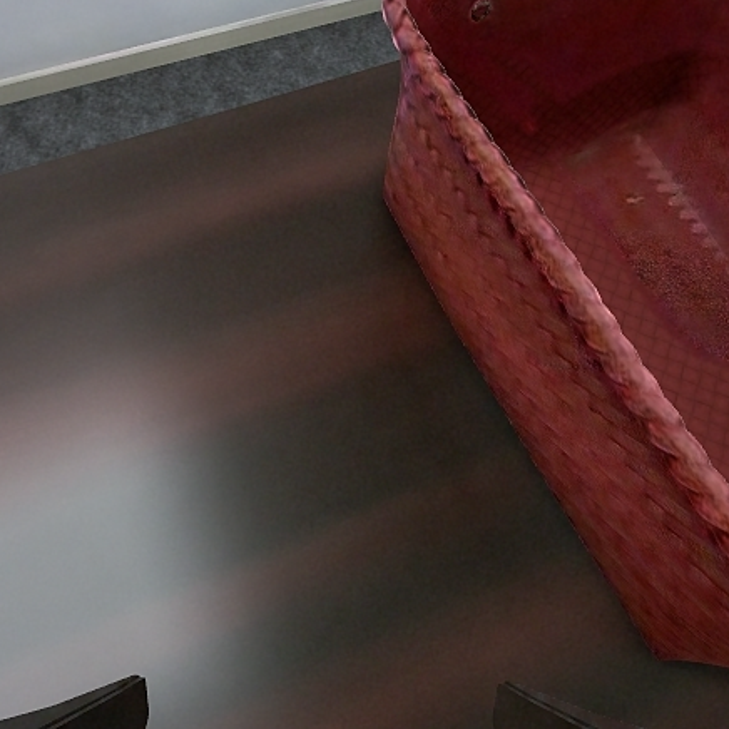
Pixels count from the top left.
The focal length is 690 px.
What advance is still needed to bring the fingertips level with the spot at (490, 233) in inches? Say it as you would aloud.
eight inches
Estimate the distance between the camera and the spot at (463, 341). I need it in inches. Say it as you would aloud.
seventeen inches
Relative to my fingertips, how far to the side is the spot at (490, 233) in inches? Say it as you would aloud.
right: three inches
